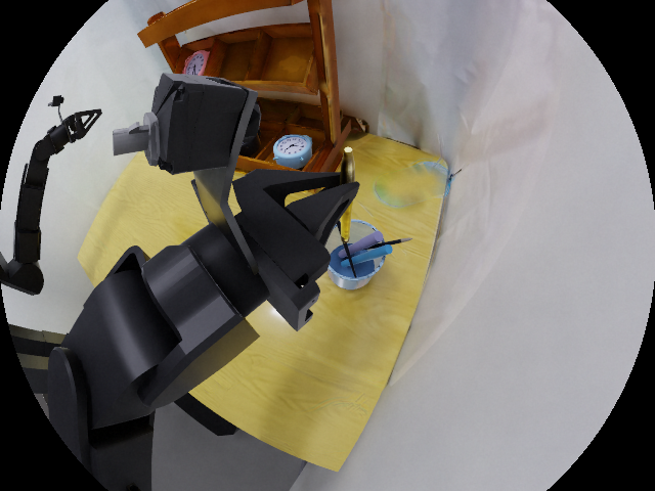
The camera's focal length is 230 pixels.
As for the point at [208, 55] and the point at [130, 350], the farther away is the point at [208, 55].
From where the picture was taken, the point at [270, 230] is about 0.105m away.
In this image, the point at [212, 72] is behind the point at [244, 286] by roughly 0.256m.
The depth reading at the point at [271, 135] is 0.545m.
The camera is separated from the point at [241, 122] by 0.054m.
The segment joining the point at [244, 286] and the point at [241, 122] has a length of 0.075m.
